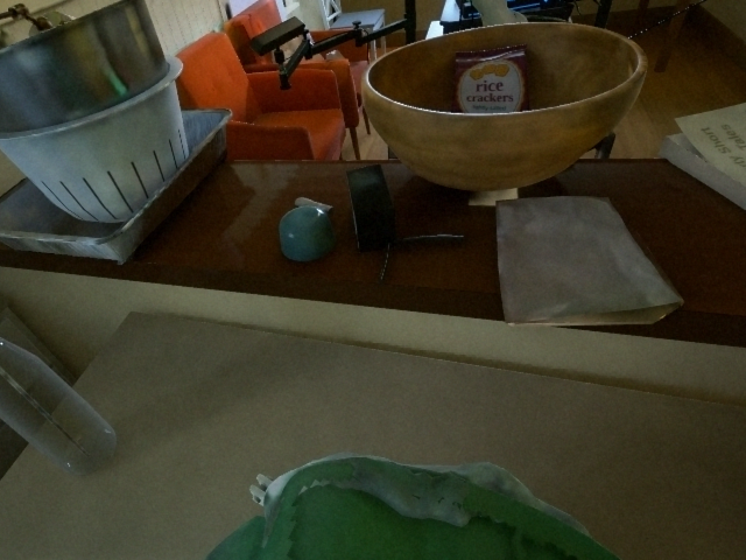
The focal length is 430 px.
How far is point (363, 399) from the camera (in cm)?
51.7
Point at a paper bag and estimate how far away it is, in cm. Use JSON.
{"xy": [583, 267], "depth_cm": 38.2}
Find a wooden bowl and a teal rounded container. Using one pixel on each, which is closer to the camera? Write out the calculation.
Wooden bowl: pixel (575, 109), depth: about 35.6 cm
Teal rounded container: pixel (304, 230), depth: about 45.3 cm
Depths: 35.6 < 45.3
Closer: wooden bowl
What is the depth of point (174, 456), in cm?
50.3
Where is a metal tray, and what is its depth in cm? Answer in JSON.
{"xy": [9, 218], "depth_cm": 58.0}
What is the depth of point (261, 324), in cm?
64.0
